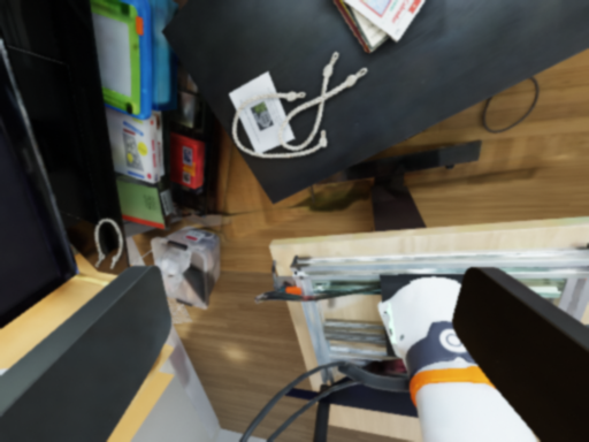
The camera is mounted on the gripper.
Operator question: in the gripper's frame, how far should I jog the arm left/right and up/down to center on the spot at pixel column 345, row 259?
right by 100 mm and down by 206 mm
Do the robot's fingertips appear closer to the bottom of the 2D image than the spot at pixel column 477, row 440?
no
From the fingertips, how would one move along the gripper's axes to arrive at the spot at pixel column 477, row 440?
right by 174 mm, down by 240 mm and forward by 81 mm
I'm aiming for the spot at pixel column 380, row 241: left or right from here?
right
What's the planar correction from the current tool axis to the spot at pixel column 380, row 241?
right by 161 mm and down by 158 mm
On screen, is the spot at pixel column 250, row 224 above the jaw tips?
yes
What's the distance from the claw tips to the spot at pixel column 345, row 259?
approx. 440 mm
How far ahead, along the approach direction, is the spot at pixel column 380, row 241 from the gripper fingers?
approx. 362 mm
